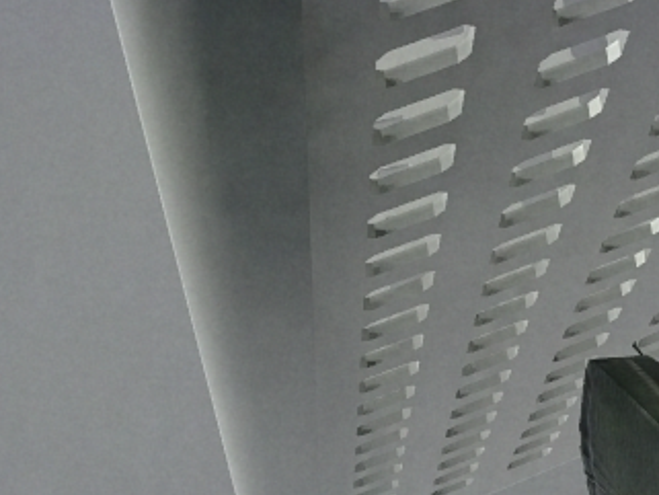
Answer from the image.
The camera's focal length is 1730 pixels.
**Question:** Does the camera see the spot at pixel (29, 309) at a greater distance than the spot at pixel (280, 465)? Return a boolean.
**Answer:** true

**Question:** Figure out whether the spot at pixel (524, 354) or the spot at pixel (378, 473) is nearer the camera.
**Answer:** spot at pixel (524, 354)

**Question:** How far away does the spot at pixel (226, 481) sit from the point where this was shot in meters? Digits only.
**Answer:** 0.467

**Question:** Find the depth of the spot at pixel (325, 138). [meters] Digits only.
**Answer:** 0.133

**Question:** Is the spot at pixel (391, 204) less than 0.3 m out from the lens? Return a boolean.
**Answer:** true

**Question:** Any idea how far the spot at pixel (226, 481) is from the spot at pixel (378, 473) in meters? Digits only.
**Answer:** 0.213

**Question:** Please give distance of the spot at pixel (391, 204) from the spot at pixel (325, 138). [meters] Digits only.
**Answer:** 0.020

